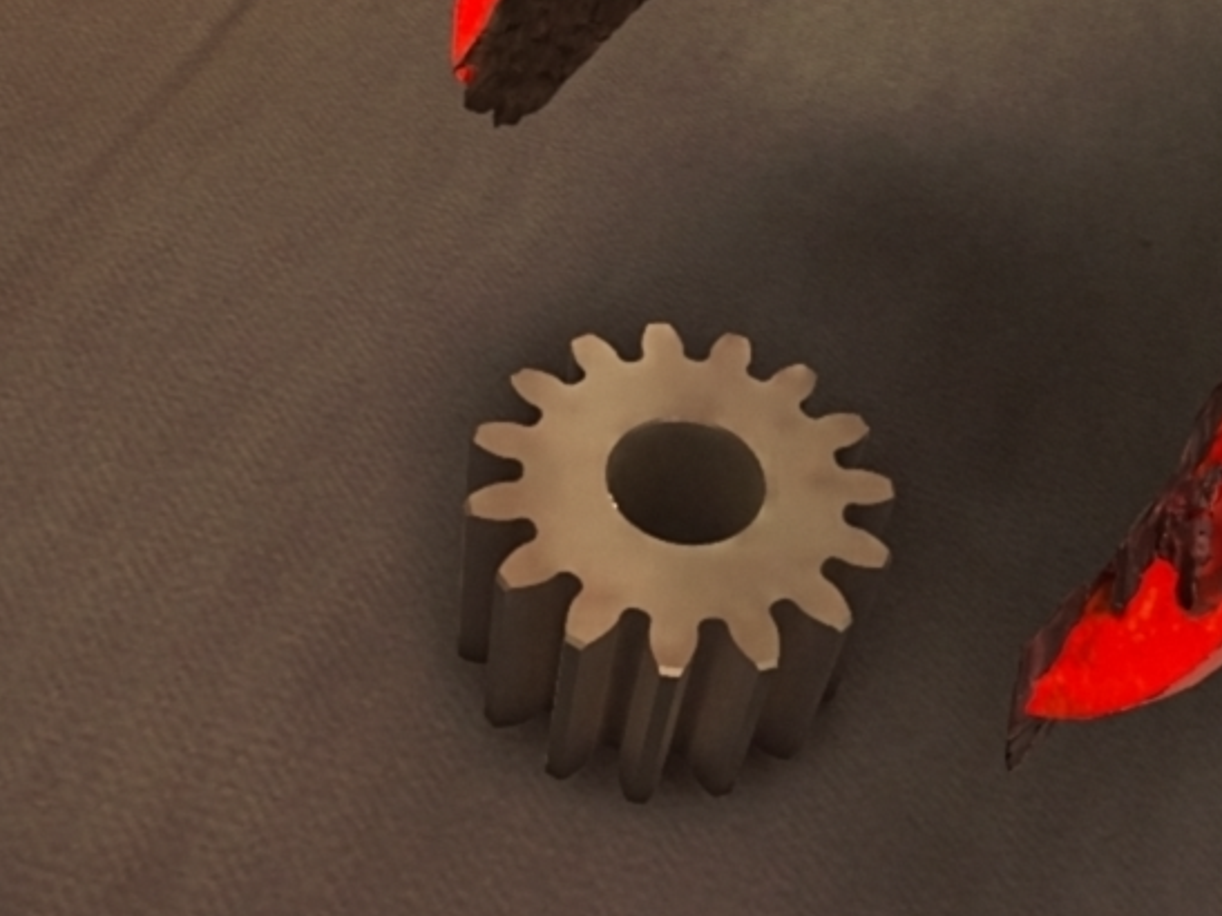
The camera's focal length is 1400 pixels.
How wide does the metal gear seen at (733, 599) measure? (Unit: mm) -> About 40 mm
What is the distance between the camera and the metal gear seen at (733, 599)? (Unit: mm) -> About 127 mm
